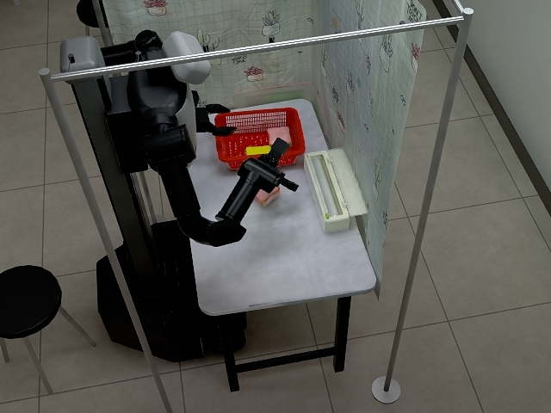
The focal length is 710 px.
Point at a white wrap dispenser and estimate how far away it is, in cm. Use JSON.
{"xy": [349, 184], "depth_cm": 261.8}
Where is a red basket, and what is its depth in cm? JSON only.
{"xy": [294, 125], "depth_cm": 280.9}
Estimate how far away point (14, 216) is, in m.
3.617
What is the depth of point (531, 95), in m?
3.526
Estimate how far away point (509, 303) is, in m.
3.215
